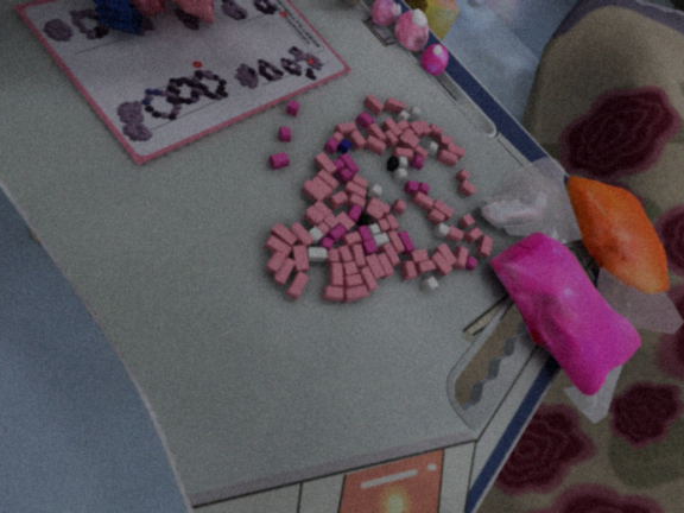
the pink bag located at (532, 286) ↔ the surface at (181, 385) distance	24 centimetres
the surface at (605, 505) farther than the orange bag located at (638, 266) by	11 centimetres
the pink bag located at (532, 286) depth value	25 centimetres
the translucent whitish bag located at (546, 210) camera depth	30 centimetres
the surface at (553, 297) camera distance	25 centimetres
farther item, the surface at (181, 385) vs the surface at (160, 115)	the surface at (160, 115)
the surface at (482, 108) depth	34 centimetres
the surface at (105, 276) distance from viewpoint	18 centimetres
